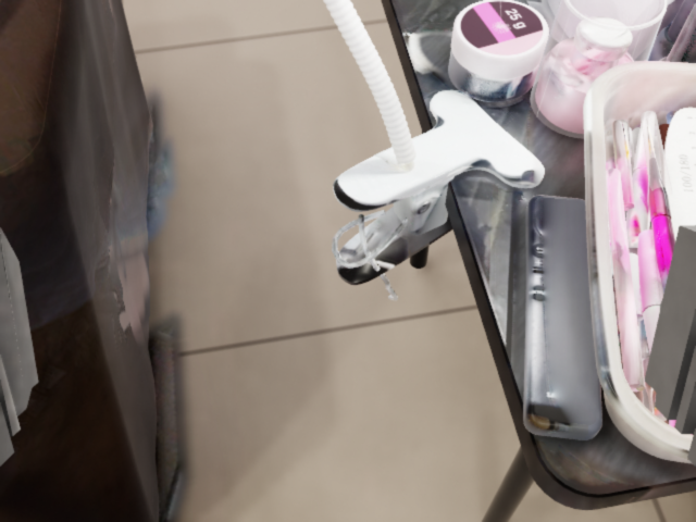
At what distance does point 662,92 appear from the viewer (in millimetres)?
369

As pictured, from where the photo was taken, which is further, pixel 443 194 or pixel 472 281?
pixel 443 194

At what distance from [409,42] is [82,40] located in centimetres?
46.1

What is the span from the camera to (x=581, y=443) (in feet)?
0.993

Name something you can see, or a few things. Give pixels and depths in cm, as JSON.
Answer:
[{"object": "gel jar", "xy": [464, 82], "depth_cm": 40.9}, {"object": "bright pink brush", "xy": [665, 222], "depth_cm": 32.1}]

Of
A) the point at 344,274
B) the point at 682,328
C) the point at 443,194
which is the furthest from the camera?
the point at 344,274

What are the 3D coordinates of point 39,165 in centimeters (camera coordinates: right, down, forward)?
(-26.0, -8.0, 61.4)

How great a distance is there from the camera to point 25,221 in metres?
0.620

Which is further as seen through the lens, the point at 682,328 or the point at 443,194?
the point at 443,194

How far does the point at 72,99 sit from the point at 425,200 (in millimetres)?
452

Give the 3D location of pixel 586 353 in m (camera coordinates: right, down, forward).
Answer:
(0.102, 0.040, 0.312)

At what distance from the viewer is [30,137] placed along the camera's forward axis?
2.026 ft

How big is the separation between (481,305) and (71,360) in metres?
0.498

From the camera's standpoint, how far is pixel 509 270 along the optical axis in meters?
0.351

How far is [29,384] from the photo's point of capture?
3.71 inches

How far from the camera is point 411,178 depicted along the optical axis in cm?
37.0

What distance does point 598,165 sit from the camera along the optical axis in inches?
12.85

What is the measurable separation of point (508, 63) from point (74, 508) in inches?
28.29
